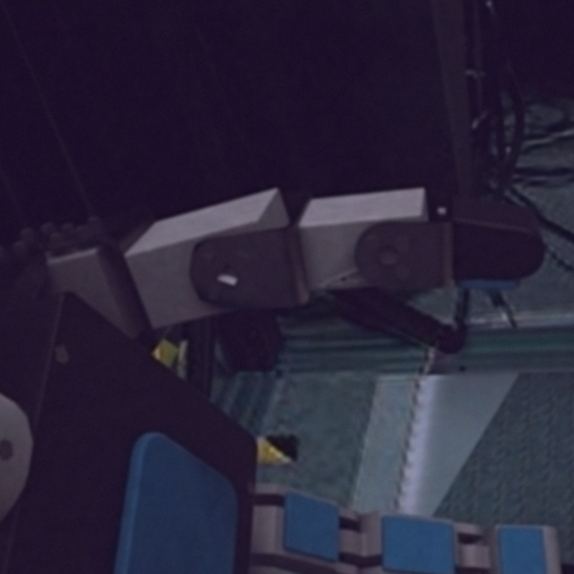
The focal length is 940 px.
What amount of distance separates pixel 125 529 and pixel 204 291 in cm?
6.8

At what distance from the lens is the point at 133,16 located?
1.208 meters

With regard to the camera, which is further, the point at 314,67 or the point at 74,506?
the point at 314,67

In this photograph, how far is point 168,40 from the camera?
124.3 cm

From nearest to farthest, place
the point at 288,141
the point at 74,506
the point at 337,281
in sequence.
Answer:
the point at 74,506
the point at 337,281
the point at 288,141

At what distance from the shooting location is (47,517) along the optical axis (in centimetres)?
22.5

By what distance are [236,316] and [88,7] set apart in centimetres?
54.0

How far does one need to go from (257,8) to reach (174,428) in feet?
4.509

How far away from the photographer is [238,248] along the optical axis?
0.851 ft

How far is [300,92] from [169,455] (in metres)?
1.427

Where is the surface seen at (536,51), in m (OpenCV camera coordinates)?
(0.567, -0.535, 2.120)

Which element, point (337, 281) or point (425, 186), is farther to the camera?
point (425, 186)

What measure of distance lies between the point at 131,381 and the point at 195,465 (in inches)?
1.40

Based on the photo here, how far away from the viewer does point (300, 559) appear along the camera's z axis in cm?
35.0

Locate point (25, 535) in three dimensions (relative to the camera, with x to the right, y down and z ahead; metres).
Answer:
(-0.060, 0.057, 0.217)

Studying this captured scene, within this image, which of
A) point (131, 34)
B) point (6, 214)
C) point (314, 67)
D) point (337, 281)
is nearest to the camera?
point (337, 281)

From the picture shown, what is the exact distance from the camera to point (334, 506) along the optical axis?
1.207 ft

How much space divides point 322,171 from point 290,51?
0.790ft

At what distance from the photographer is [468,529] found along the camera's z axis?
39.3 centimetres

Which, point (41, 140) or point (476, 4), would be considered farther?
point (476, 4)

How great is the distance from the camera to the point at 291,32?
157.3 cm

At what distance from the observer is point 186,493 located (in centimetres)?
27.6

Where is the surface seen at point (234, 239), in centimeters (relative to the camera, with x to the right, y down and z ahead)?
(-1.4, -1.3, 25.8)
